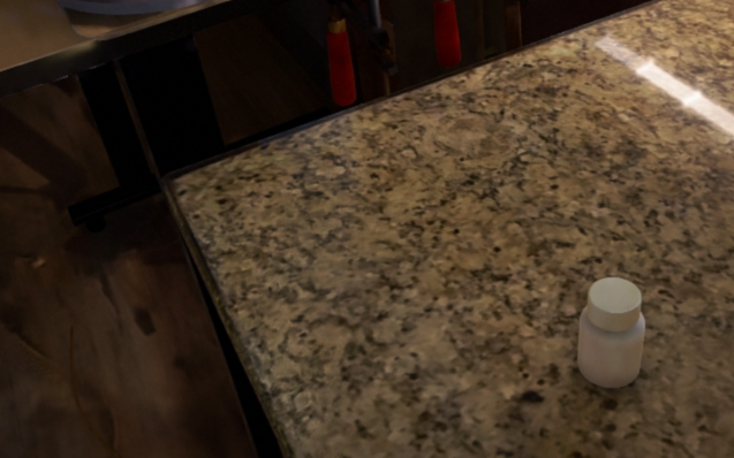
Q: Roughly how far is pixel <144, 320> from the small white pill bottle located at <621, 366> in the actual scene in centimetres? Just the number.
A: 142.8
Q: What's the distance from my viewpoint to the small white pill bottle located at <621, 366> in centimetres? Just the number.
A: 45.5
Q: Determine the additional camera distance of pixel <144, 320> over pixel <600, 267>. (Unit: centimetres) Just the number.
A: 121.4
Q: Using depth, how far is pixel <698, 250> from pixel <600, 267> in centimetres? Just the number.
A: 6.3
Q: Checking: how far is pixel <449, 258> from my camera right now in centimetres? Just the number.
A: 56.0
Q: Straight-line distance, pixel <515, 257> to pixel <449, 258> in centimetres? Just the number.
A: 4.2
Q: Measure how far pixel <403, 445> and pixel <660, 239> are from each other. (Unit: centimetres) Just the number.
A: 22.0
